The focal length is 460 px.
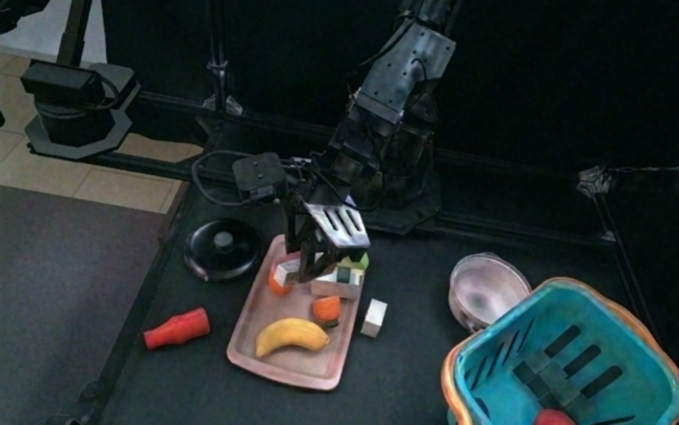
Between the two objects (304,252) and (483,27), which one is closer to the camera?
(304,252)

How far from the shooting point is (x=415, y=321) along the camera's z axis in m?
0.660

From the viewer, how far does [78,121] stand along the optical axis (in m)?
0.718

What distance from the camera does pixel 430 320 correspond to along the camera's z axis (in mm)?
666

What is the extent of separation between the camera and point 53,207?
5.259 feet

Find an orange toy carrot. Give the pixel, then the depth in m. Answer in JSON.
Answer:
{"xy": [331, 308], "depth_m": 0.615}

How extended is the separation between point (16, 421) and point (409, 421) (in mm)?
1120

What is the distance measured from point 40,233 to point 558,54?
160.0 centimetres

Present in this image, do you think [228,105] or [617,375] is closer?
[617,375]

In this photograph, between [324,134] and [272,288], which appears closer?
[272,288]

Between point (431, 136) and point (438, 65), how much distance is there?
0.776 ft

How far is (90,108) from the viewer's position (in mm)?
709

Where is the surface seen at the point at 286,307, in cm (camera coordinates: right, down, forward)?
(-7.4, 13.3, 64.1)

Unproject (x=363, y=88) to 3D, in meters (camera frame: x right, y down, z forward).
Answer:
(0.023, -0.117, 0.433)

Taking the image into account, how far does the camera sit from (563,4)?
2.256 ft

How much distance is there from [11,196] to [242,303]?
141.7 cm

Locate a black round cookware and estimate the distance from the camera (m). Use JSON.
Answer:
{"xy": [225, 242], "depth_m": 0.663}

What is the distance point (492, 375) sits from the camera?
0.617 metres

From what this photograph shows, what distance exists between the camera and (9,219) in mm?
1546

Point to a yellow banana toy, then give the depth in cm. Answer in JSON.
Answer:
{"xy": [313, 334], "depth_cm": 58.7}
